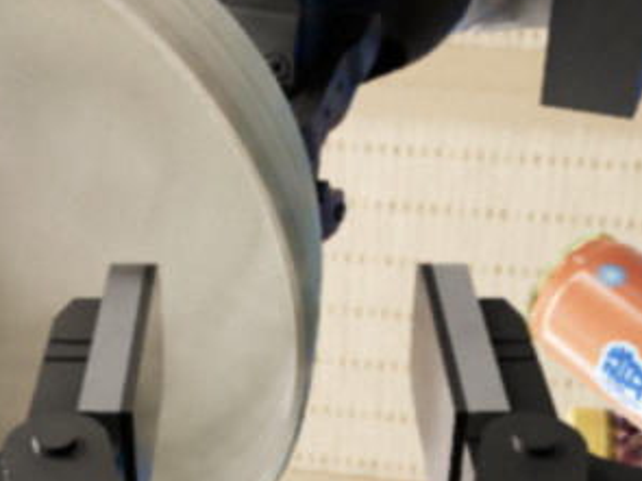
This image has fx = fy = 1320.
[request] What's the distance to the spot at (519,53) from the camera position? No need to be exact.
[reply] Roughly 134 centimeters.
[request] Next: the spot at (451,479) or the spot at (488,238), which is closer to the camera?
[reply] The spot at (451,479).
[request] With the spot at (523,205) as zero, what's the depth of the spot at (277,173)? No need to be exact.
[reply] Roughly -122 centimeters.
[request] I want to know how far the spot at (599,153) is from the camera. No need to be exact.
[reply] Roughly 136 centimeters.
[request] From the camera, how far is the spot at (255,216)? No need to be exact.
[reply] Roughly 23 centimeters.
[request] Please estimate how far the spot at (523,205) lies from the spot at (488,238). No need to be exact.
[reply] Roughly 5 centimeters.
